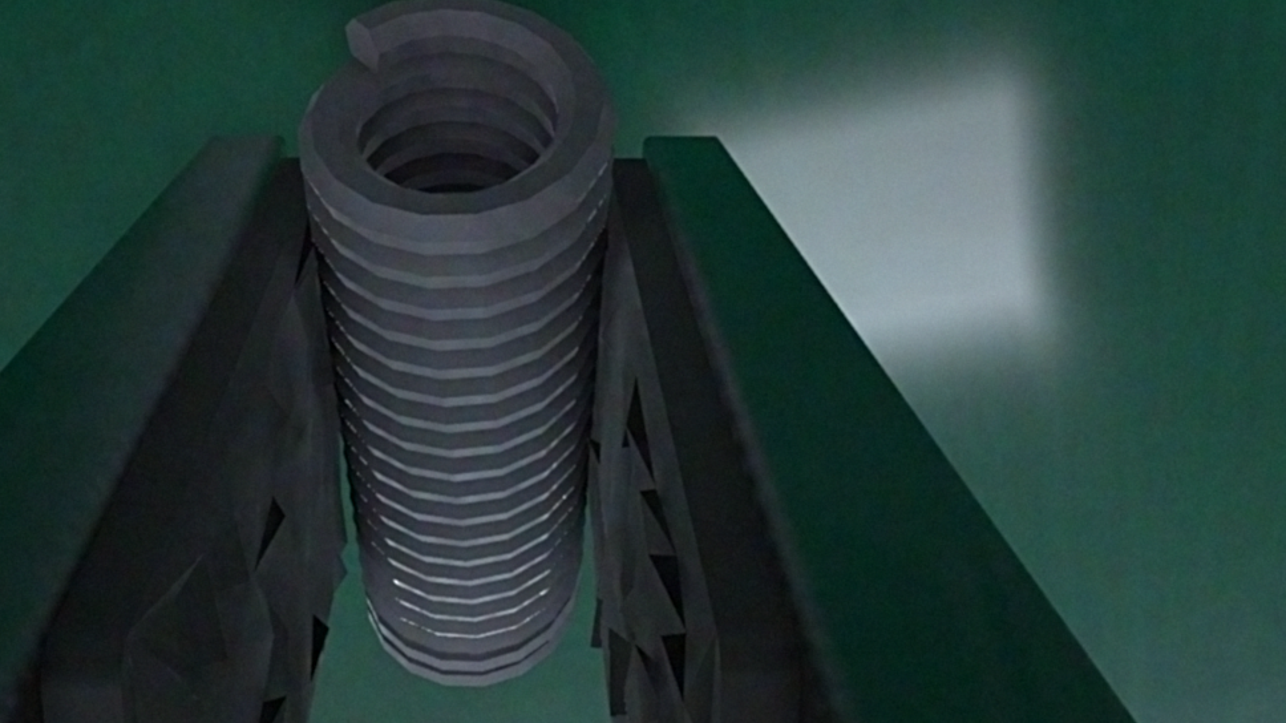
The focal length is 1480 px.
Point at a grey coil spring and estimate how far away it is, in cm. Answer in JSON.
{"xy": [456, 283], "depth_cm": 6.1}
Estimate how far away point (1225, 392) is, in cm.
14.9
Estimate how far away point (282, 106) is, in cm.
11.5
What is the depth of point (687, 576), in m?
0.043
